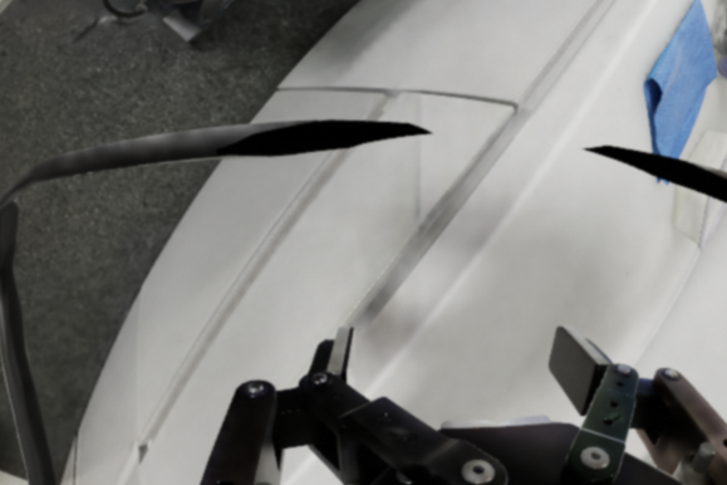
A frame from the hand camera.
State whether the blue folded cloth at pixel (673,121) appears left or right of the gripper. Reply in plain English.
For the blue folded cloth at pixel (673,121), it's right.
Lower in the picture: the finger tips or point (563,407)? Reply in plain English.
Point (563,407) is lower in the picture.
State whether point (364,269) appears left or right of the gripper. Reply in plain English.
Left for point (364,269).
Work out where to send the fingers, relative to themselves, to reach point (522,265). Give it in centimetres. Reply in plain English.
6.2 centimetres right, 1.0 centimetres up and 8.2 centimetres forward.
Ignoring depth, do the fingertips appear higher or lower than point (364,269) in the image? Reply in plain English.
The fingertips are lower in the image.
